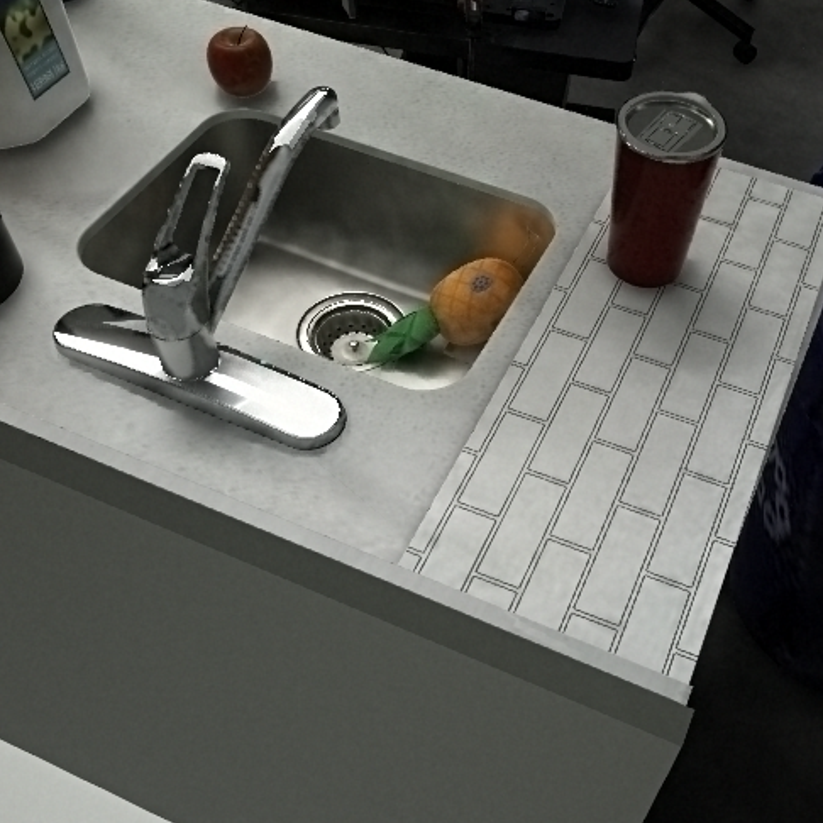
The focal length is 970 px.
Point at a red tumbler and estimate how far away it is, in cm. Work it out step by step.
Position in the image: (669, 190)
Edge pixels: (609, 205), (699, 217)
Apparent size = √((699 − 609)² + (217 − 205)²) = 91 px
Real size ≈ 7.5 cm
Depth = focal length × real size / apparent size = 970 × 7.5 / 91 = 79.9 cm
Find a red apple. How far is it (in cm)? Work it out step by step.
Position in the image: (232, 51)
Edge pixels: (236, 27), (243, 97)
Apparent size = √((243 − 236)² + (97 − 27)²) = 70 px
Real size ≈ 6.7 cm
Depth = focal length × real size / apparent size = 970 × 6.7 / 70 = 92.8 cm
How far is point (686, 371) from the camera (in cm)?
80.8
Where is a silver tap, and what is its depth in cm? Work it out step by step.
Position in the image: (176, 354)
Edge pixels: (166, 373), (310, 90)
Apparent size = √((310 − 166)² + (373 − 90)²) = 318 px
Real size ≈ 24.8 cm
Depth = focal length × real size / apparent size = 970 × 24.8 / 318 = 75.6 cm
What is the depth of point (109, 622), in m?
0.774
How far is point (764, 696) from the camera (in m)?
1.601
